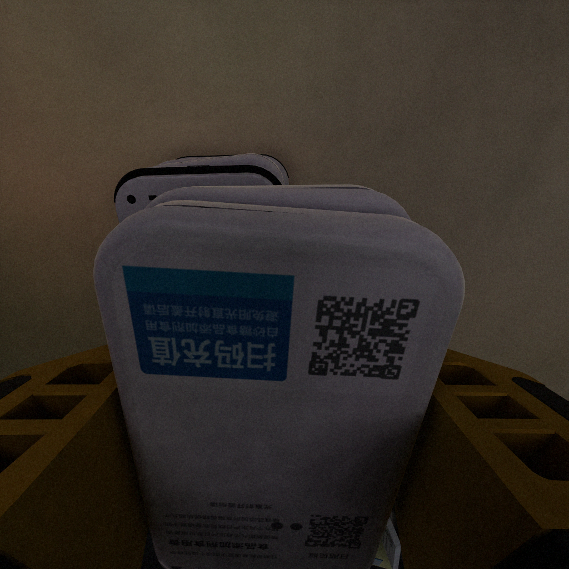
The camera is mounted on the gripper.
**Question:** depth check: the spot at pixel [47, 525] beyond the spot at pixel [196, 463]?
A) Yes
B) No
**Answer:** B

**Question:** please estimate depth for the white rounded slab @ [230, 359]
A) 10.6 centimetres
B) 5.2 centimetres
**Answer:** B

**Question:** Find which of the spot at pixel [116, 196] and the spot at pixel [33, 554] lies farther from the camera.
A) the spot at pixel [33, 554]
B) the spot at pixel [116, 196]
**Answer:** B

**Question:** Is the camera closer to the spot at pixel [204, 454] than to the spot at pixel [20, 484]?
A) No
B) Yes
**Answer:** A

**Question:** Find out if the spot at pixel [540, 462] is farther than 9.2 centimetres from the camera
A) No
B) Yes
**Answer:** A

**Question:** How long would a straight line from the white rounded slab @ [230, 359] to the spot at pixel [196, 463] be?
A) 2.8 centimetres
B) 5.6 centimetres
**Answer:** A

